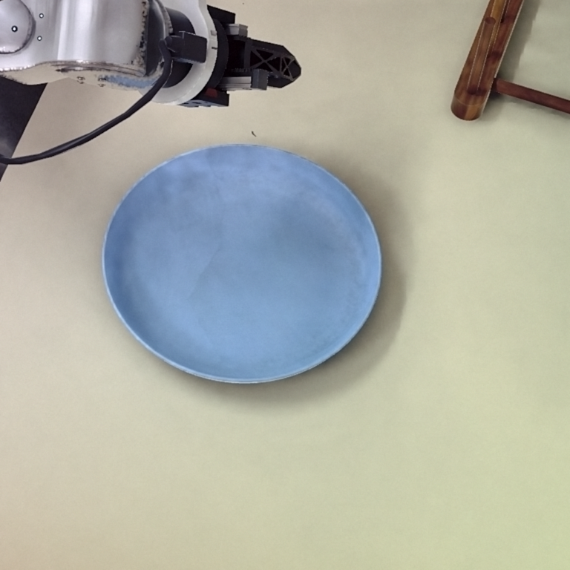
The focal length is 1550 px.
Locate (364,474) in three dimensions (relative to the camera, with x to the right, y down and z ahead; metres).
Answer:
(0.052, 0.124, 1.010)

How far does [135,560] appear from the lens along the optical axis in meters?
0.970

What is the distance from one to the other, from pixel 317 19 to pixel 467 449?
37.7 centimetres

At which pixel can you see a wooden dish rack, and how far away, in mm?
(479, 56), 1118 mm

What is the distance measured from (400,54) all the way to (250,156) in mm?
166

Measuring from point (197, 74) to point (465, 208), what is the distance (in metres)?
0.269

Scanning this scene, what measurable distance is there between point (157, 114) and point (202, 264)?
0.138m

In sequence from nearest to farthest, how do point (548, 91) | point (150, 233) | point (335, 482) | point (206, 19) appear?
point (206, 19)
point (335, 482)
point (150, 233)
point (548, 91)

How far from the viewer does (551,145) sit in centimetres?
115.8

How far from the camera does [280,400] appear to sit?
1.034m

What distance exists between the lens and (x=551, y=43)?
3.969 ft

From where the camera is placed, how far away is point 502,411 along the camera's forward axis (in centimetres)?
104.0

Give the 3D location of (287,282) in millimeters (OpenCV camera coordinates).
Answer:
(2, -2, 1076)

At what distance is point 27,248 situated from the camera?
1.083m

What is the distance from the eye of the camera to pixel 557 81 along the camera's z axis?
1190mm

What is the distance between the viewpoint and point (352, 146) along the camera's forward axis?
1146 mm

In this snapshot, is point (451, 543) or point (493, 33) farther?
point (493, 33)

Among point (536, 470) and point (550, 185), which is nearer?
point (536, 470)

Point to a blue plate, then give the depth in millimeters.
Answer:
[271, 265], 1082 millimeters
